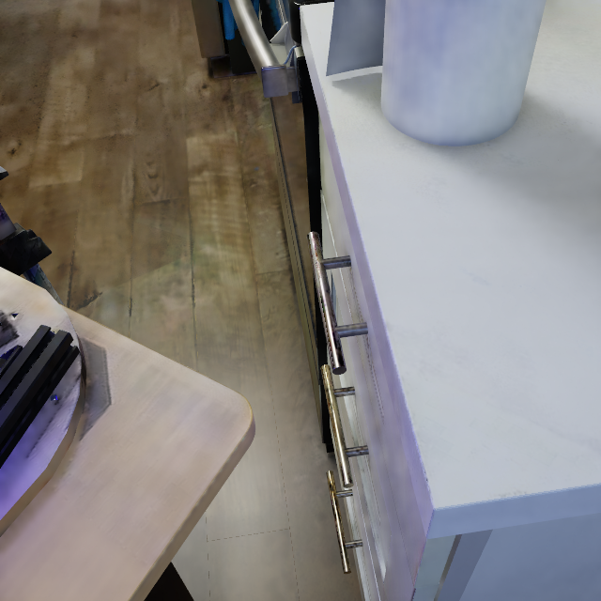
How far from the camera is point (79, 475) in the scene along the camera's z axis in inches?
17.00

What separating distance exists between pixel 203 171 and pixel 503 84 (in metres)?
1.525

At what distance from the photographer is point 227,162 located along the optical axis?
1906 millimetres

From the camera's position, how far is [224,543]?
1215mm

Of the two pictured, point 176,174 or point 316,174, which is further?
point 176,174

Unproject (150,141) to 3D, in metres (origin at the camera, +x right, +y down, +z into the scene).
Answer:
(-0.450, -0.479, 1.990)

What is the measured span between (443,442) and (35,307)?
0.338 metres

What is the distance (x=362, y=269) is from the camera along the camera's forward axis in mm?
433

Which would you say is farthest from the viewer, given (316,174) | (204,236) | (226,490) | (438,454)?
(204,236)

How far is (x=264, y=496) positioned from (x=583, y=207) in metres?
0.982

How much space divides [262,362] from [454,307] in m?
1.107

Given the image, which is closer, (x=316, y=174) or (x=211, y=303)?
(x=316, y=174)

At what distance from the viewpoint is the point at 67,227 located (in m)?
1.771

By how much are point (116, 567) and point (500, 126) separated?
0.383 m

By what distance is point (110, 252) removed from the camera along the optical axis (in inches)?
67.09

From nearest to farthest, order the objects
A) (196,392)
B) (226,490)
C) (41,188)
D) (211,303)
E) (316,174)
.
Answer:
(196,392), (316,174), (226,490), (211,303), (41,188)

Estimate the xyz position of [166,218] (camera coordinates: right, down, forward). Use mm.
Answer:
(-359, -220, 1773)

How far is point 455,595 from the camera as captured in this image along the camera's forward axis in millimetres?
507

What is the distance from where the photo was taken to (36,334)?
462 mm

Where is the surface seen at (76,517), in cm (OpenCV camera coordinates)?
(-14.0, 13.6, 41.4)

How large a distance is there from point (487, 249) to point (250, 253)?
4.253ft

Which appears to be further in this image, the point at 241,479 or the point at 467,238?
the point at 241,479

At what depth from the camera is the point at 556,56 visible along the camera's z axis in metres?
0.533
